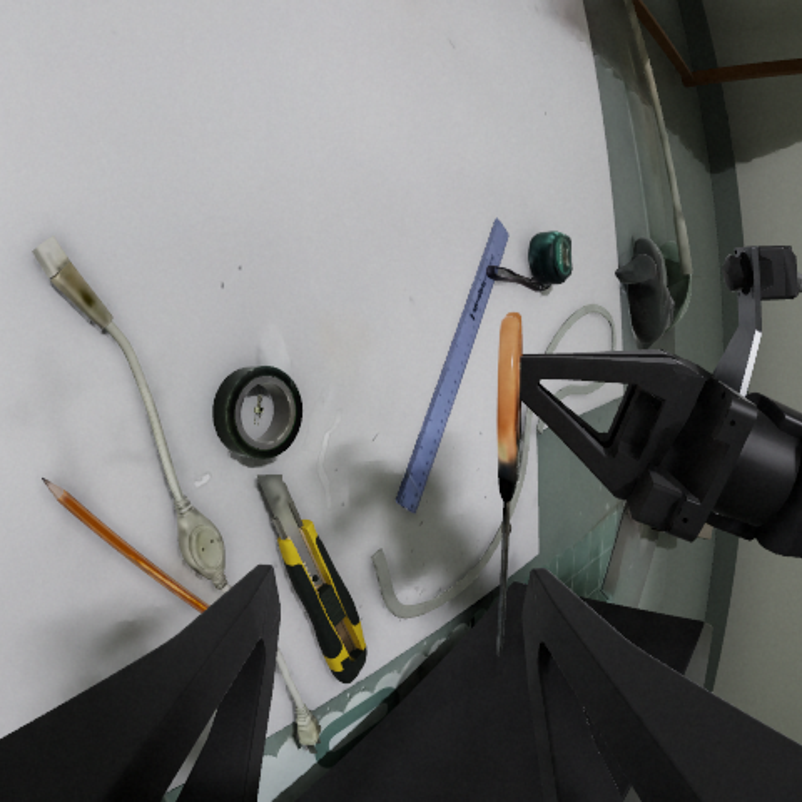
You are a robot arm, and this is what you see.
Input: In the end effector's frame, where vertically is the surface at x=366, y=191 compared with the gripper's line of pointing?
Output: That's 1.9 in up, gripper frame.
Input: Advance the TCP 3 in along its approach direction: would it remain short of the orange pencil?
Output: Yes
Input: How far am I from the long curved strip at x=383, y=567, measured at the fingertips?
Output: About 13.7 in.
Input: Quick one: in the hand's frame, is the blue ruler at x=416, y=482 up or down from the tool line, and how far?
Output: It's 7.5 in down.
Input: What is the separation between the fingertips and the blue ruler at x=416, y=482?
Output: About 14.6 in.
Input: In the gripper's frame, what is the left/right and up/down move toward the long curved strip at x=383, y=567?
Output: Move the gripper 0.8 in left and 9.2 in down.
